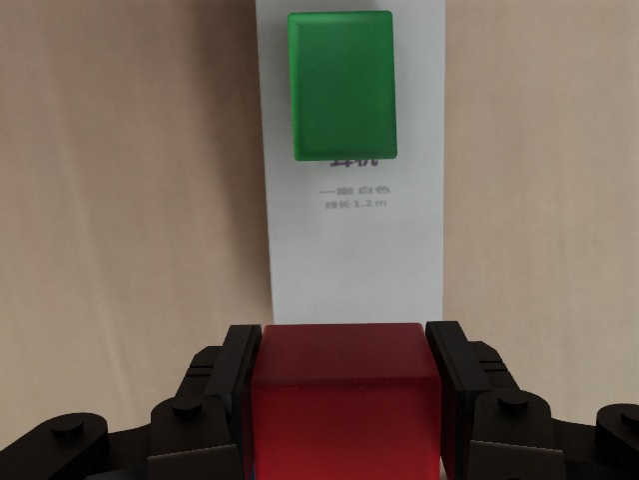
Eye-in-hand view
In the wrist-mounted camera's picture, how far above or below the tool's aim does the green block seen at <355, 98> appear? (in mm) Number only. Count up as positive.
Answer: +58
What's the depth to the green block seen at <355, 98>? (in mm) Number only.
Answer: 181
sideways offset the green block seen at <355, 98> vs gripper
(in mm) Number only. Use signs: + is right.
Answer: +3
